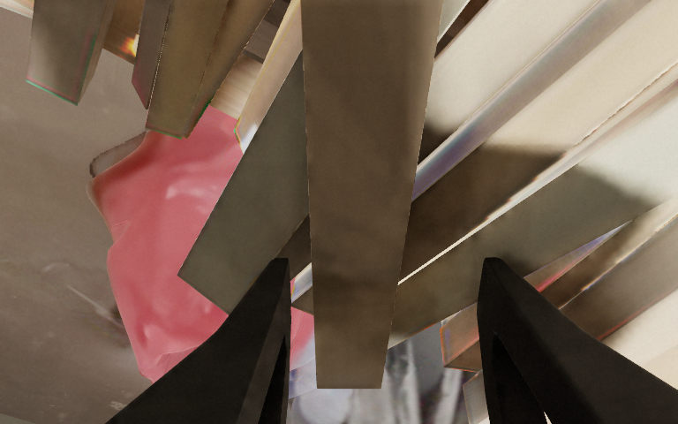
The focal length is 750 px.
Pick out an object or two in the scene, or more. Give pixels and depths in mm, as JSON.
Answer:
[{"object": "wooden slat", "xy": [374, 183], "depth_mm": 113}]

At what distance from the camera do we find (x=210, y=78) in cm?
17.0

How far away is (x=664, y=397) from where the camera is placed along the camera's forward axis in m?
0.09

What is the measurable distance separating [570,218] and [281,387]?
0.06m

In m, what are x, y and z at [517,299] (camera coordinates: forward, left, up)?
(0.118, -0.028, -0.014)

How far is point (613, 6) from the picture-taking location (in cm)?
10.1

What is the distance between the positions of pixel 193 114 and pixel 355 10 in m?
0.11

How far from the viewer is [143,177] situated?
0.79 metres

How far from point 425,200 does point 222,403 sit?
0.206ft

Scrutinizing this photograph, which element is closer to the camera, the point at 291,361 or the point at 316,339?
the point at 316,339

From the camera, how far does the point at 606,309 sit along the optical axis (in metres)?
0.13

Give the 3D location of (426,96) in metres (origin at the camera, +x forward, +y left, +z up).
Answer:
(0.097, -0.011, 0.015)

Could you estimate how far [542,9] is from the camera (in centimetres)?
10.5

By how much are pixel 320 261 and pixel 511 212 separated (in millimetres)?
35

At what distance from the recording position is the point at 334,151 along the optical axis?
0.11 metres

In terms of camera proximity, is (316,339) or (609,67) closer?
(609,67)

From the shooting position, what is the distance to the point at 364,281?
13.9 cm

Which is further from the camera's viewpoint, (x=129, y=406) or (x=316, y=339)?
(x=316, y=339)
